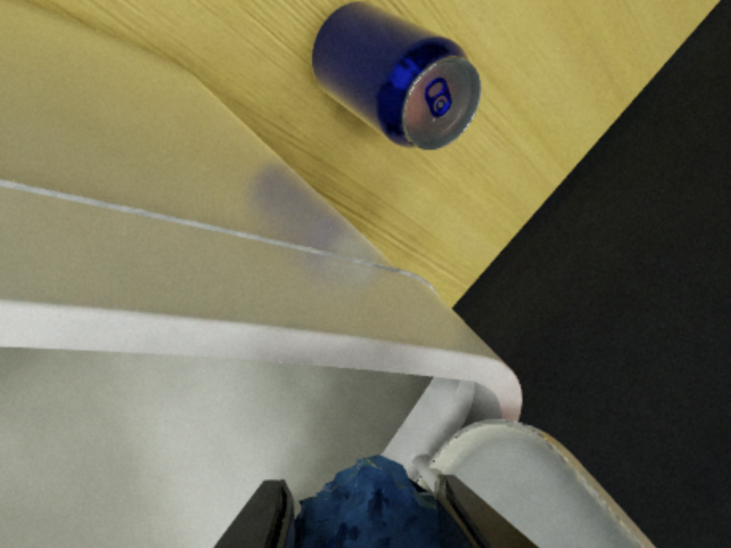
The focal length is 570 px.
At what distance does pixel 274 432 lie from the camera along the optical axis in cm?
29.5

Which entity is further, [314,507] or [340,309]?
[340,309]

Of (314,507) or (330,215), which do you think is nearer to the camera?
(314,507)

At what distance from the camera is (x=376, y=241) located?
0.529 m

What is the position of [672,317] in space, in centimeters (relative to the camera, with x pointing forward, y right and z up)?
(45.9, 23.6, -3.5)

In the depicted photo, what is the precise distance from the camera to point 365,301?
5.92 inches

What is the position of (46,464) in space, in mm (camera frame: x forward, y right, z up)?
(298, -175, -105)

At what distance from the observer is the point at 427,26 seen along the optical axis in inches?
16.94

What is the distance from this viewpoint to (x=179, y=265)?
0.385 feet

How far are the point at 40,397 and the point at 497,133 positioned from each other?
1.390ft

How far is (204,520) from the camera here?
30.7 cm

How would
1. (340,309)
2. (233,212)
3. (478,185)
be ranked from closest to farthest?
(340,309)
(233,212)
(478,185)

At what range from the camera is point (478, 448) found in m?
0.192

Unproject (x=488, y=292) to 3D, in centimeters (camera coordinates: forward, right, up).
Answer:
(63.5, 13.2, -2.1)

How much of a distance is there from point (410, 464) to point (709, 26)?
0.582 m

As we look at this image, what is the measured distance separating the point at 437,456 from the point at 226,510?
0.165m

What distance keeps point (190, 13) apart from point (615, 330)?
1.317 feet

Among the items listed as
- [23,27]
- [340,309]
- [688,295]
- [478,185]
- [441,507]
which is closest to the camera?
[441,507]

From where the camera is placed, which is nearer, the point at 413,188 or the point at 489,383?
the point at 489,383

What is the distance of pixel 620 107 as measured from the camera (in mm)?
597

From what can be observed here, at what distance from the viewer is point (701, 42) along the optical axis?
23.03 inches

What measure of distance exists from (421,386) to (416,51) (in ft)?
0.616

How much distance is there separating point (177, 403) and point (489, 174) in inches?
14.02
